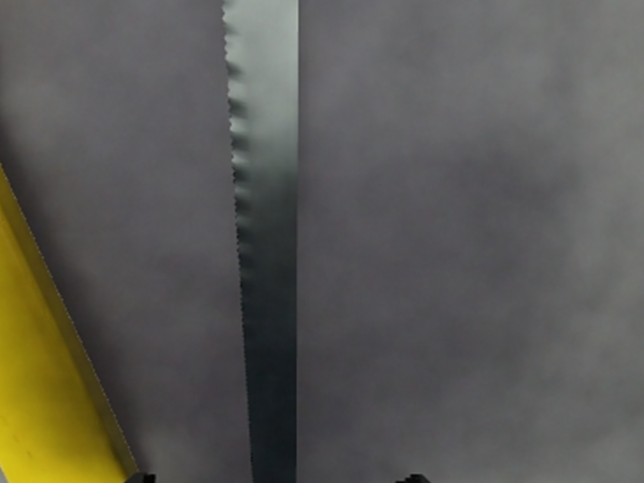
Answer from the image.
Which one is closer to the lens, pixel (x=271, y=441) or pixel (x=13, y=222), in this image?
pixel (x=13, y=222)

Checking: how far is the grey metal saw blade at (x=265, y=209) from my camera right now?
0.088 meters

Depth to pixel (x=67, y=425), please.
0.105 meters

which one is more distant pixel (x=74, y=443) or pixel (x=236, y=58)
pixel (x=74, y=443)

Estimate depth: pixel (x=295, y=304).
0.101 meters

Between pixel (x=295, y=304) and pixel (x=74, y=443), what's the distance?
0.058 meters

